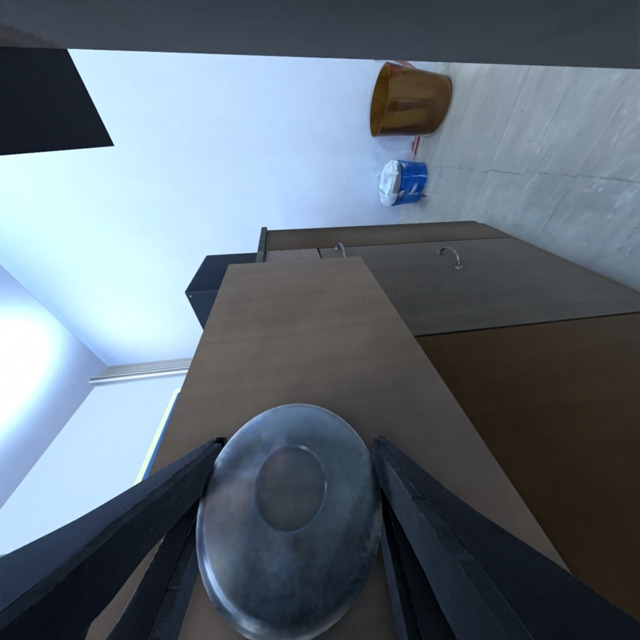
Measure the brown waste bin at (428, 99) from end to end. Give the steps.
Actual size ≈ 38.2 cm
Endpoints: (372, 97), (446, 114)
Apparent size = √((446 - 372)² + (114 - 97)²) = 76 px
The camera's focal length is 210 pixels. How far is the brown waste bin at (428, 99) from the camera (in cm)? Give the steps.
Depth = focal length × actual size / apparent size = 210 × 38.2 / 76 = 105.6 cm
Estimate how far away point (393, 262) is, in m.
0.590
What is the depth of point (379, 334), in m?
0.157
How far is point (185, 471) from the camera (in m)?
0.053
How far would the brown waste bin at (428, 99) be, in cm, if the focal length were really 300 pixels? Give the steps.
Depth = focal length × actual size / apparent size = 300 × 38.2 / 76 = 150.8 cm
